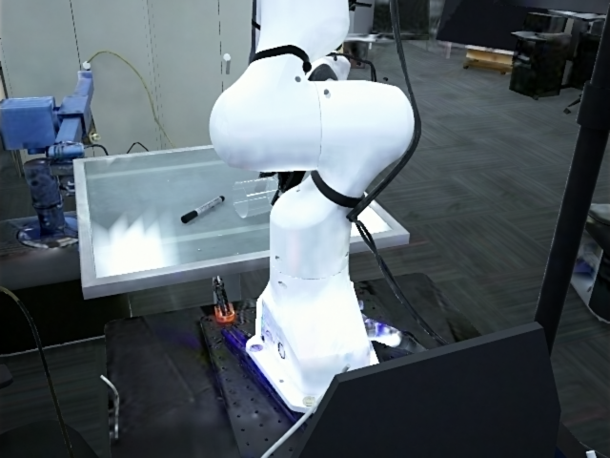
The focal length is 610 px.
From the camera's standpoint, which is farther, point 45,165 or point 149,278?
point 45,165

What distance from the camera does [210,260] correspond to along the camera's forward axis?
3.896ft

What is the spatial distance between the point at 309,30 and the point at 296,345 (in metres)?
0.40

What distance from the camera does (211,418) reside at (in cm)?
84.1

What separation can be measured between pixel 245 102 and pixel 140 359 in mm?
458

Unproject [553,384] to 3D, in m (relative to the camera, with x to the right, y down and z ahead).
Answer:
(0.197, 0.123, 0.485)

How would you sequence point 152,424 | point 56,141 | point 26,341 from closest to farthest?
point 152,424 < point 56,141 < point 26,341

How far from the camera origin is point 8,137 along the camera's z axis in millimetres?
2489

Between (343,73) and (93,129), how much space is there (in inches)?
72.34

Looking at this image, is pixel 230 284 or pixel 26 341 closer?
pixel 230 284

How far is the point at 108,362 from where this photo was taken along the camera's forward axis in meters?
0.94

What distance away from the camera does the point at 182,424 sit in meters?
0.83

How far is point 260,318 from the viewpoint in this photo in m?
0.89

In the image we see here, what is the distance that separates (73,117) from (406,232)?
167.3 centimetres

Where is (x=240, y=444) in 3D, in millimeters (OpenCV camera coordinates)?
(-83, 277, 790)

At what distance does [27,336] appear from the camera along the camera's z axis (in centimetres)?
251.0

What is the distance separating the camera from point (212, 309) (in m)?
1.07
